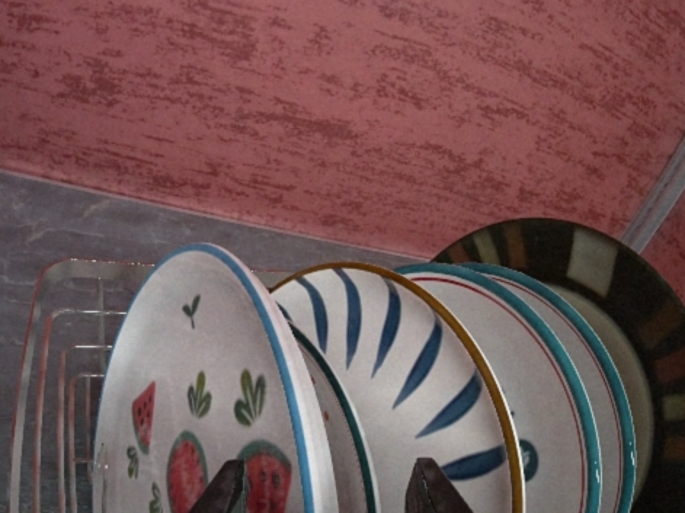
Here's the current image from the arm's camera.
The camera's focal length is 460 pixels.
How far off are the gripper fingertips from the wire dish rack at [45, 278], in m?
0.194

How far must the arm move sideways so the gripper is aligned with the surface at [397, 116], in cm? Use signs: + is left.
-7.3

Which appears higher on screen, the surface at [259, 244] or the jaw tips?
The surface at [259, 244]

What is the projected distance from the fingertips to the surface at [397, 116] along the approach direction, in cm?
40.8

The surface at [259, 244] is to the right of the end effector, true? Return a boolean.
False

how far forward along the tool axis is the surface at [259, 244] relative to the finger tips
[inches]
14.6

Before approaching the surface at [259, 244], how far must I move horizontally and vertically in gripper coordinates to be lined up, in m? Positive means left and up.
(0.069, -0.108)

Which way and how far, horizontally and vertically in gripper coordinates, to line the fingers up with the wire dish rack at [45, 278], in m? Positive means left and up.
(0.149, -0.020)

